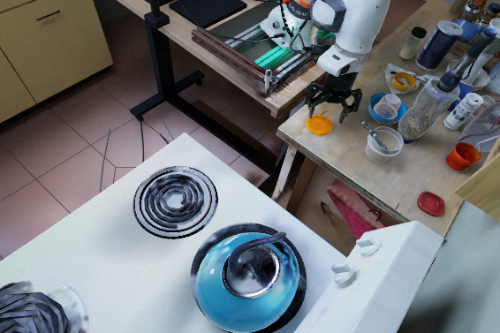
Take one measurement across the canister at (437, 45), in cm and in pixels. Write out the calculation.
Physical size ≈ 8.3 cm
Edge pixels: (428, 39), (448, 52)
Size in pixels = √((448 − 428)² + (52 − 39)²) = 24 px
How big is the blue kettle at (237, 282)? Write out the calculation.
Physical size ≈ 19.5 cm
Edge pixels: (196, 284), (298, 281)
Size in pixels = √((298 − 196)² + (284 − 281)²) = 102 px
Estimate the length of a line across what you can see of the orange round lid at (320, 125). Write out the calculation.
Physical size ≈ 8.1 cm
Edge pixels: (307, 119), (331, 131)
Size in pixels = √((331 − 307)² + (131 − 119)²) = 27 px
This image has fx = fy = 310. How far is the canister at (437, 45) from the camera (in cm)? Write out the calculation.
Depth = focal length × physical size ÷ size in pixels = 310 × 8.3 ÷ 24 = 107.2 cm
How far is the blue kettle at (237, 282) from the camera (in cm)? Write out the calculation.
Depth = focal length × physical size ÷ size in pixels = 310 × 19.5 ÷ 102 = 59.3 cm
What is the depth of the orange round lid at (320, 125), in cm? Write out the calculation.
Depth = focal length × physical size ÷ size in pixels = 310 × 8.1 ÷ 27 = 93.0 cm
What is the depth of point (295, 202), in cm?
122.2
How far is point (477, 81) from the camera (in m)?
1.09
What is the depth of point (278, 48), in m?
1.12
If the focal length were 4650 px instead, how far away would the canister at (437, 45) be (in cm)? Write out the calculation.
Depth = focal length × physical size ÷ size in pixels = 4650 × 8.3 ÷ 24 = 1608.1 cm
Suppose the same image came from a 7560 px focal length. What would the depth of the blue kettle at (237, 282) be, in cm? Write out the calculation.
Depth = focal length × physical size ÷ size in pixels = 7560 × 19.5 ÷ 102 = 1445.3 cm
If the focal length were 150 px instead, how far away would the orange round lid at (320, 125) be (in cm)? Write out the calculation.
Depth = focal length × physical size ÷ size in pixels = 150 × 8.1 ÷ 27 = 45.0 cm
